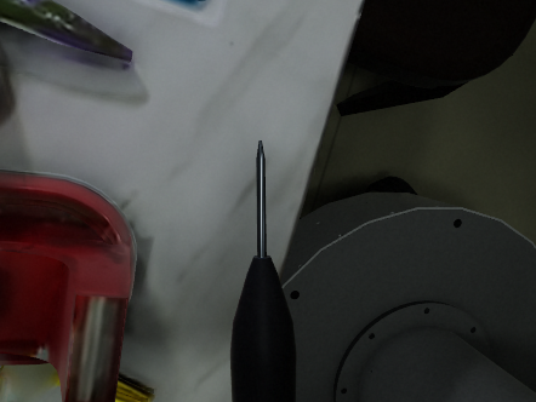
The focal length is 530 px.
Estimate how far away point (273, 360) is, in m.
0.11
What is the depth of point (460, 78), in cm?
57.9
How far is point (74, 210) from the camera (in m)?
0.18
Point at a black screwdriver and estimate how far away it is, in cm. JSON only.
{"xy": [266, 326], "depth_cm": 10.7}
